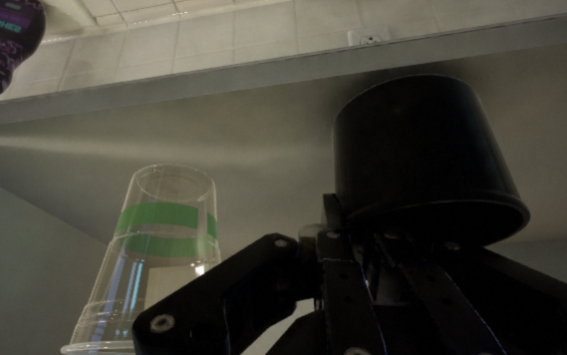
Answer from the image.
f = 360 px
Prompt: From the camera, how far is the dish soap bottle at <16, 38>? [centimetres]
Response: 58.5 centimetres.

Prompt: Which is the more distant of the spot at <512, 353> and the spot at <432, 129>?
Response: The spot at <432, 129>.

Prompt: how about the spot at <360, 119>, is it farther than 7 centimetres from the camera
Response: Yes.

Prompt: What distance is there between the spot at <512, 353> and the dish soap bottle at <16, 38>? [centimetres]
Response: 75.9 centimetres.

